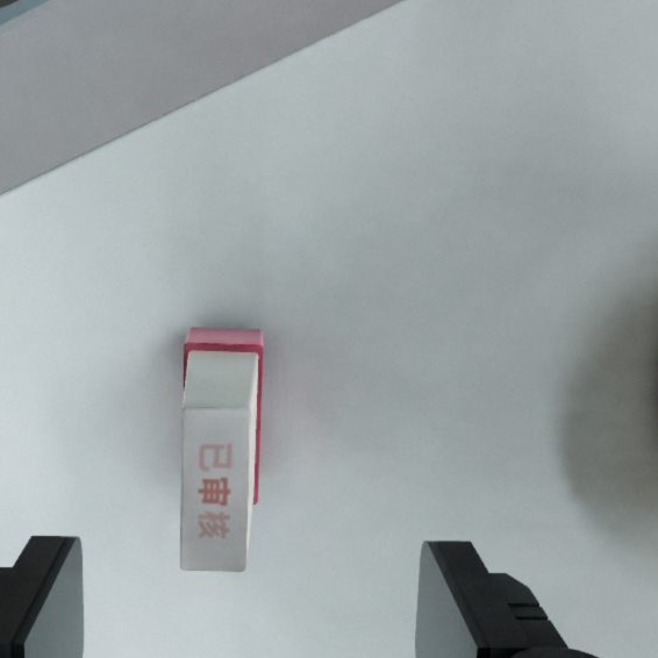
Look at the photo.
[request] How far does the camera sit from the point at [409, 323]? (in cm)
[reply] It's 24.7 cm away.
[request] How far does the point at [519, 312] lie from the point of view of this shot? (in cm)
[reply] It's roughly 24.8 cm from the lens.
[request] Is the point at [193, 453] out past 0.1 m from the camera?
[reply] yes
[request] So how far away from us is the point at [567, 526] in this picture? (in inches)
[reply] Maybe 10.2 in.
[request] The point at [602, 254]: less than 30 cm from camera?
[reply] yes
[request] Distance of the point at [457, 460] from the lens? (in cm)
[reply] It's roughly 25.4 cm from the lens.
